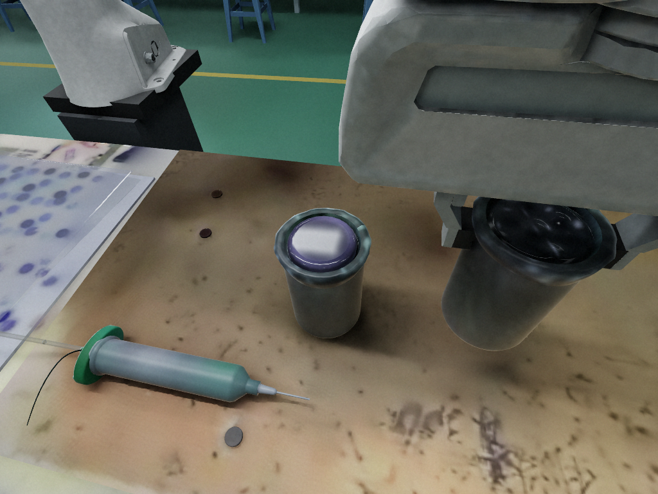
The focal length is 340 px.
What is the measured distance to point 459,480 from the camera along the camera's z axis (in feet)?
0.74

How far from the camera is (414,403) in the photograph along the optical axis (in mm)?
255

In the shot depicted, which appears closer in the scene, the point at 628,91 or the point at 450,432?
the point at 628,91

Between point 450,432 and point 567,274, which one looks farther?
point 450,432

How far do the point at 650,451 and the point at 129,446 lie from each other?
1.190ft

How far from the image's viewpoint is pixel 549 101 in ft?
0.37

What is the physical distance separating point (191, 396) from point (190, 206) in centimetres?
22.0

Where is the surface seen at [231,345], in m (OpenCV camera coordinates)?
(-0.083, 0.084, 0.289)

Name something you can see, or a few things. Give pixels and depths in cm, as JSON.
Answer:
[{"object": "transparent sheet", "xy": [19, 323], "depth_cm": 30.6}, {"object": "syringe", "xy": [215, 378], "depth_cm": 24.5}, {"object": "housing", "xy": [548, 255], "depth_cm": 16.0}, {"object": "cover", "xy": [329, 242], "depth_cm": 22.7}]

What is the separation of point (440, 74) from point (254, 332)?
0.25 metres

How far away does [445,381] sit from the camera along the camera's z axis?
0.27m

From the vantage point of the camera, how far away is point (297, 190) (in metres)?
0.41

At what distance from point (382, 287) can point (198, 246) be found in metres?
0.20

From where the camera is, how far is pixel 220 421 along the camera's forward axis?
252mm

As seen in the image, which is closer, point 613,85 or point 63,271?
point 613,85

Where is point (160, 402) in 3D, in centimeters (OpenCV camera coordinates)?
(-12.9, 12.0, 26.2)

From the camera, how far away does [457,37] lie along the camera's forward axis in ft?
0.31

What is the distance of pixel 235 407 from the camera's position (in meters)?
0.26
